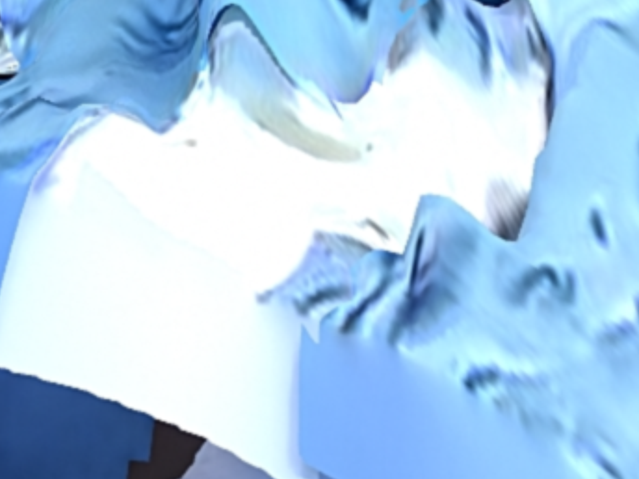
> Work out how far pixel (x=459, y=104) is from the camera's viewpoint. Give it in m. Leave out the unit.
2.4
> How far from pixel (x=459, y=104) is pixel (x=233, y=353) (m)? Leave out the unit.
0.3
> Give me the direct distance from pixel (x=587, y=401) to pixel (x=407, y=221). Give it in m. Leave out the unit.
0.2
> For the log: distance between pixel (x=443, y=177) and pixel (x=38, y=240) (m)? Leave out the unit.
0.3
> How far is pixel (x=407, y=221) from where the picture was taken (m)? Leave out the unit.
2.4
